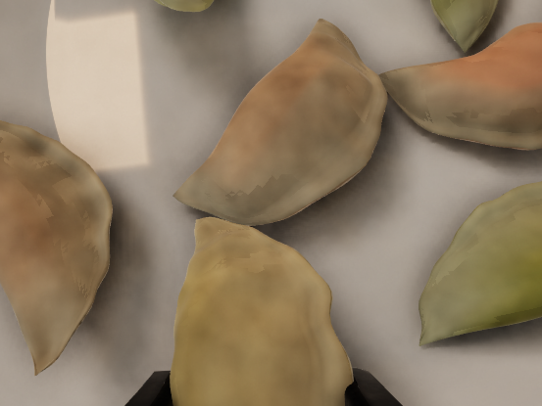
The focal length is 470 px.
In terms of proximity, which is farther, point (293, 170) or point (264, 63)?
point (264, 63)

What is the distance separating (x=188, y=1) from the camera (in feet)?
0.318

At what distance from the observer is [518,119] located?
10.8 cm

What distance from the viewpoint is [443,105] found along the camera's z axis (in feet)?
0.364

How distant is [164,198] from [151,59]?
0.039 meters

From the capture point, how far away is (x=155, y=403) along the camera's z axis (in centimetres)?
6.6

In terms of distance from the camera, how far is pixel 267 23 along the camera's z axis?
0.413 feet

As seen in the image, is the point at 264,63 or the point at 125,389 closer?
the point at 125,389

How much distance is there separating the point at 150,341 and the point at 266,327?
0.046m

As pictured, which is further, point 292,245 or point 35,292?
point 292,245

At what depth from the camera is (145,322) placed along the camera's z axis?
0.355 ft

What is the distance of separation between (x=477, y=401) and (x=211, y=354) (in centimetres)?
6.8

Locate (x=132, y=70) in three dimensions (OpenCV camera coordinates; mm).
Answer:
(-37, -35, 123)

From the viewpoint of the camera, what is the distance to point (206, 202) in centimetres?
10.9

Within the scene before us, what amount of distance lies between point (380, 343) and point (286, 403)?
4.6cm

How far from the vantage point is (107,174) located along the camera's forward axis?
11.7 centimetres

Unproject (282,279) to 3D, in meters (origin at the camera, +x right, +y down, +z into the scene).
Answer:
(0.002, 0.013, 0.080)
